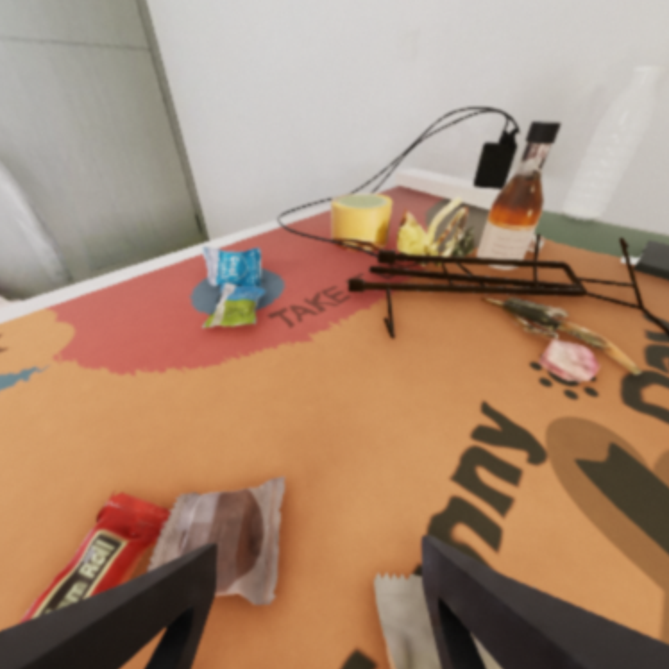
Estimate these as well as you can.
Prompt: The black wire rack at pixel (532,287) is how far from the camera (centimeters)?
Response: It's roughly 28.8 centimeters from the lens.

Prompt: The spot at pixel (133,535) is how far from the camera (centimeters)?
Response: It's roughly 14.3 centimeters from the lens.

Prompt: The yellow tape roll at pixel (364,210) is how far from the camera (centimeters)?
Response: It's roughly 33.2 centimeters from the lens.

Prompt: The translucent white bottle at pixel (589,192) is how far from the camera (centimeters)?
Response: It's roughly 41.4 centimeters from the lens.

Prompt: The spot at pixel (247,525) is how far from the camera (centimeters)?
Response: It's roughly 13.8 centimeters from the lens.

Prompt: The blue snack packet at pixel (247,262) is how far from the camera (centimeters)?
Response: It's roughly 30.2 centimeters from the lens.

